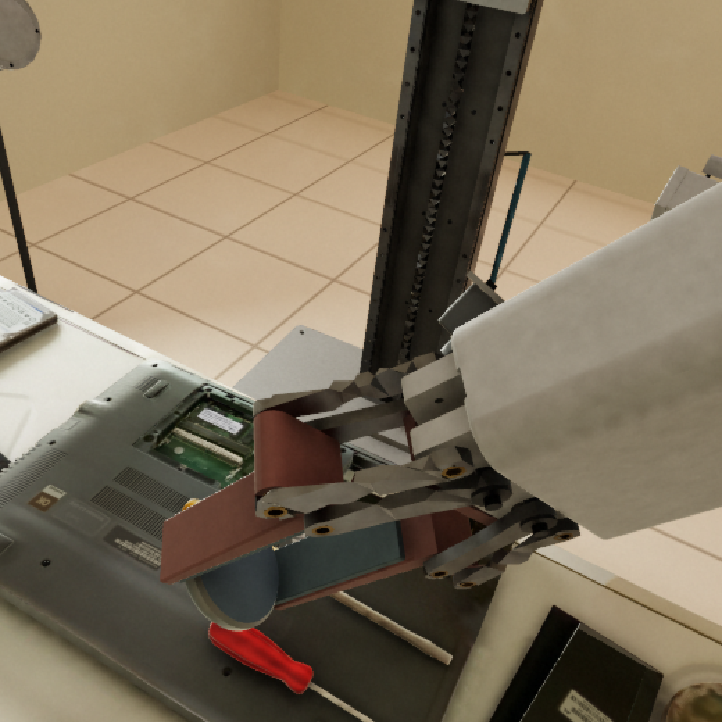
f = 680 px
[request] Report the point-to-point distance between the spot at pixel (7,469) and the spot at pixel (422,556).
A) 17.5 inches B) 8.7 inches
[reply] A
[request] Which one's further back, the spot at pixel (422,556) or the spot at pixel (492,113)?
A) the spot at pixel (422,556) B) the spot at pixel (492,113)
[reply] B
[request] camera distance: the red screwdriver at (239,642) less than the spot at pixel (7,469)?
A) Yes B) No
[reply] A
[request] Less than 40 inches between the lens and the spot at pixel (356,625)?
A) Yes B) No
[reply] A
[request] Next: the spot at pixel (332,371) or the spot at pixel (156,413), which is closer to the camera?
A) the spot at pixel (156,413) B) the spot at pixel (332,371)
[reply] A
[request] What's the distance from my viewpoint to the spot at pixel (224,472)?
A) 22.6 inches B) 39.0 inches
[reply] A
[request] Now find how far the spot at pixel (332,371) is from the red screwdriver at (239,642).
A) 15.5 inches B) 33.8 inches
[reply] B
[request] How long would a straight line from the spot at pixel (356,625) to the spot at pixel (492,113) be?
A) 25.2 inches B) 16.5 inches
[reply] A
